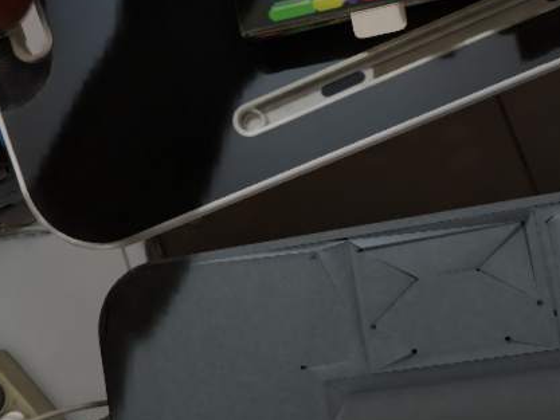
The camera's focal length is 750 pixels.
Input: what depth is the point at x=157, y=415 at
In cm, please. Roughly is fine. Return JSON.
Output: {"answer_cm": 53}
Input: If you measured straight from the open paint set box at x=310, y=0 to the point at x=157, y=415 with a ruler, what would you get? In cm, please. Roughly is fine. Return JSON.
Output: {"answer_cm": 30}
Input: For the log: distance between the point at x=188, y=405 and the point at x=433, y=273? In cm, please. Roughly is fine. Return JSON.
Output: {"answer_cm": 19}
